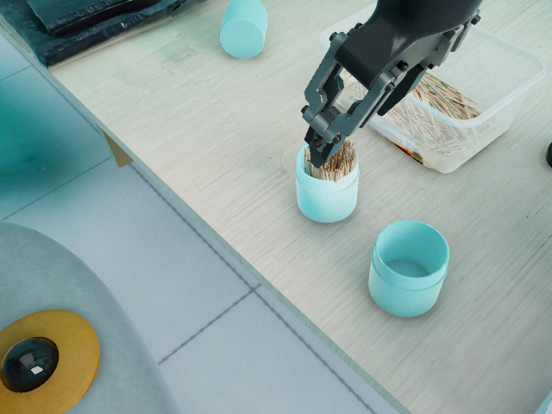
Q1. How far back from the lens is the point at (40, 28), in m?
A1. 0.608m

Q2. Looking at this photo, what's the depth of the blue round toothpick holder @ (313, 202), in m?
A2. 0.404m

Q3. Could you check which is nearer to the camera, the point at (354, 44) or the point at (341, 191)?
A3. the point at (354, 44)

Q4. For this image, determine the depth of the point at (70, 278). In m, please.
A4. 0.454m

